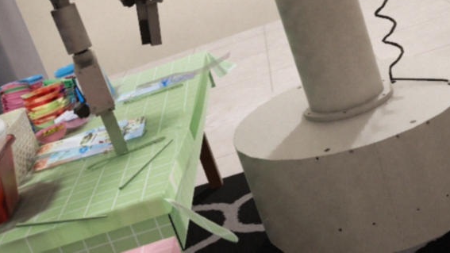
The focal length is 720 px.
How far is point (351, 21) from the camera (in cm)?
139.0
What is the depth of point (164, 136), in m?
1.38
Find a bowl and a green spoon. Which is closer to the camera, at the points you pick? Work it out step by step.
Bowl: at (43, 93), depth ~ 175.5 cm
Green spoon: at (86, 169), depth ~ 136.0 cm
Compare the depths: 136.0 < 175.5
Closer to the camera: green spoon
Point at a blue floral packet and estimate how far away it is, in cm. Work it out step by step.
Location: (143, 86)
Edges: (119, 98), (227, 58)
Apparent span = sqrt((227 - 119)**2 + (98 - 58)**2) = 115 px
Actual span ~ 29.7 cm
Distance = focal length * actual span / apparent span = 720 * 29.7 / 115 = 185.9 cm
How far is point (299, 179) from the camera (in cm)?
132.7
